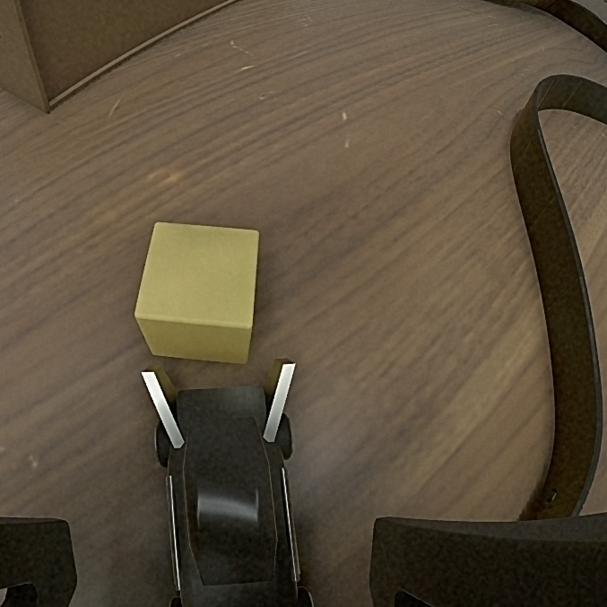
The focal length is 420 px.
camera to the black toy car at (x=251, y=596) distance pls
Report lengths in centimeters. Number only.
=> 7.4
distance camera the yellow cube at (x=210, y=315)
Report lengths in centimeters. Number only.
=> 8.8
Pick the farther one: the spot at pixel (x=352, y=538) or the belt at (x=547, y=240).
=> belt at (x=547, y=240)
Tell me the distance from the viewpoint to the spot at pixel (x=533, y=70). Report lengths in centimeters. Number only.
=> 23.1
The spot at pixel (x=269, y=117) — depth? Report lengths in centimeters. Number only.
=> 15.7
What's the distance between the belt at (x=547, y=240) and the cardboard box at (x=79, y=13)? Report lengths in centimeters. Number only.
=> 20.4
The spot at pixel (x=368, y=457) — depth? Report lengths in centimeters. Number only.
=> 10.5
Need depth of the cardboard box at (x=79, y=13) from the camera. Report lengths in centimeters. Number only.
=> 12.5
